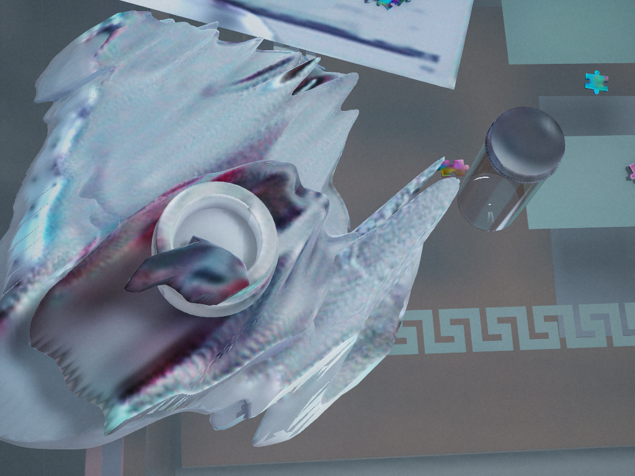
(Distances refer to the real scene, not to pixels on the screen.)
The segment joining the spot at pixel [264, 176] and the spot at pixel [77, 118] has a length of 18 cm.
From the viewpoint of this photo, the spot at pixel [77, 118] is 81 cm away.
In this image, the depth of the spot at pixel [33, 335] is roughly 70 cm.
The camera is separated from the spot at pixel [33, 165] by 81 cm.
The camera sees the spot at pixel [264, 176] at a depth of 72 cm.
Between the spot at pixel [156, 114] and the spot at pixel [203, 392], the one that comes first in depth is the spot at pixel [203, 392].
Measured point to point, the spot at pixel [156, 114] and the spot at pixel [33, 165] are 10 cm apart.
